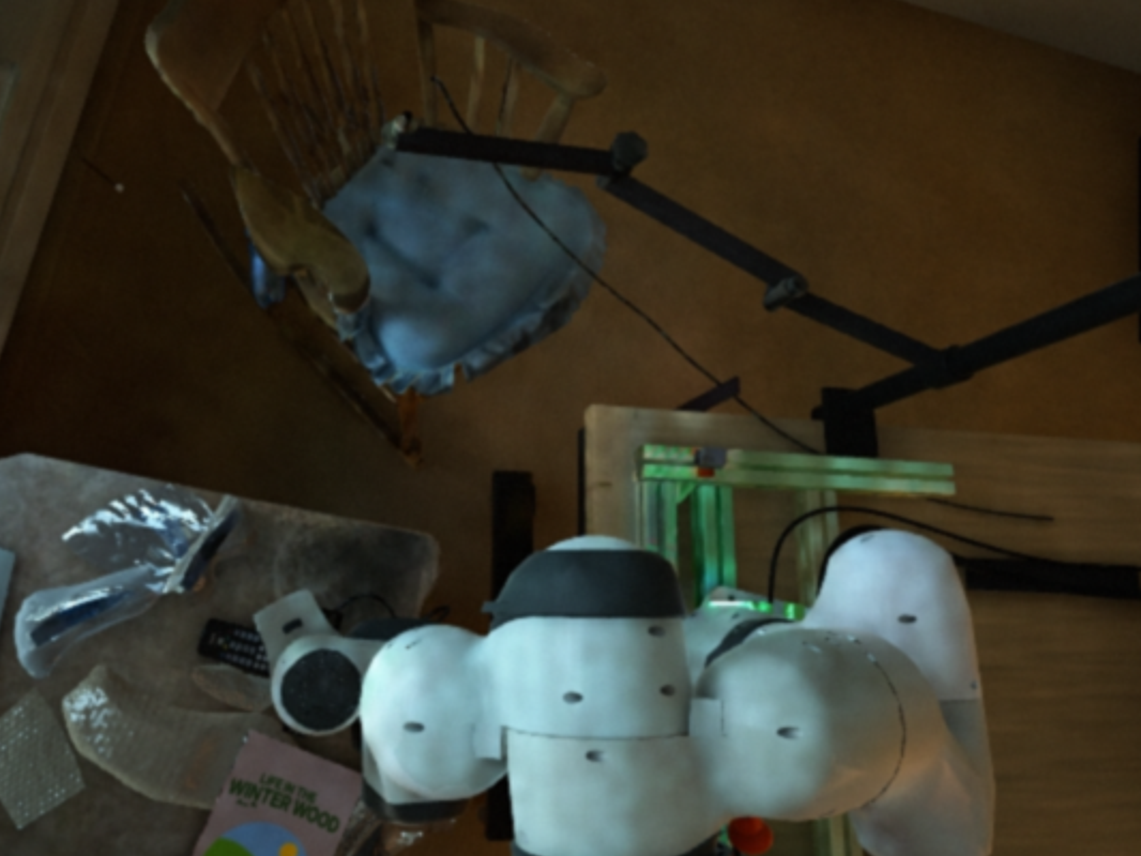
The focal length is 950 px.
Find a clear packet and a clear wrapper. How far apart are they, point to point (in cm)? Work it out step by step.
Clear packet: at (195, 587), depth ≈ 112.4 cm
Clear wrapper: at (172, 527), depth ≈ 116.9 cm
Offset in the image plane ≈ 7.6 cm
Depth offset = 116.9 - 112.4 = 4.5 cm
Total distance = √(offset in the image plane² + depth offset²) = √(7.6² + 4.5²) = 8.8 cm
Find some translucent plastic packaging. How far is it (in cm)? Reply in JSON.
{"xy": [193, 771], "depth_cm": 108.6}
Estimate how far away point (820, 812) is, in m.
0.532
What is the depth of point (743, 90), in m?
2.199
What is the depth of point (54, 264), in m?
1.777
